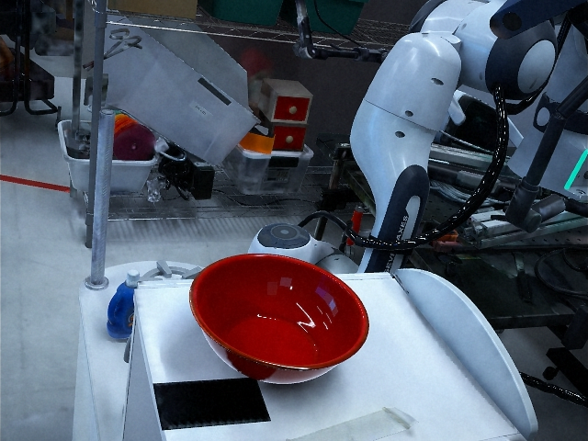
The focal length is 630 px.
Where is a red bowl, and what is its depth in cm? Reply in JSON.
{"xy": [269, 292], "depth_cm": 61.5}
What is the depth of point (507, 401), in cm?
56.4
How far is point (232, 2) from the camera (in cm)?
188.6
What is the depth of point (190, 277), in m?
1.259
